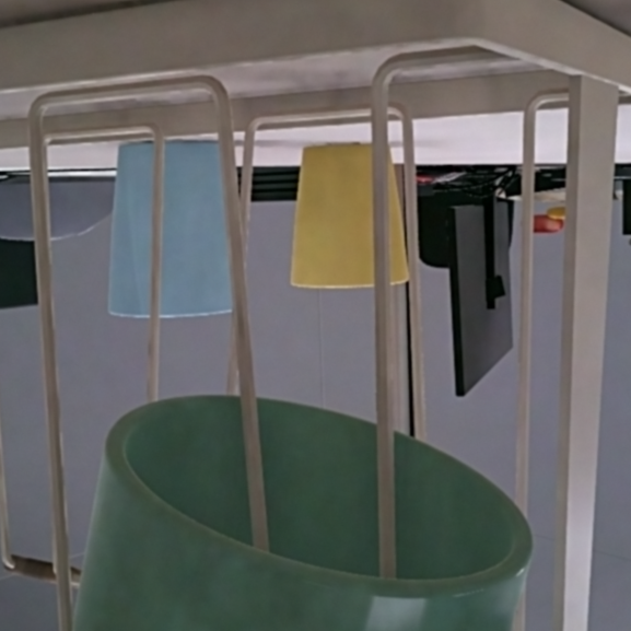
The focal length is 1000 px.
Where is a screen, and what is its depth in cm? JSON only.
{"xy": [485, 289], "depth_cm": 188.1}
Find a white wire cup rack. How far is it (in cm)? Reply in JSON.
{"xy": [399, 10], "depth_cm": 12.1}
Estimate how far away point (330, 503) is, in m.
0.181
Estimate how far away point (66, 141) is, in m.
0.314
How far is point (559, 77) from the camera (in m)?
0.234
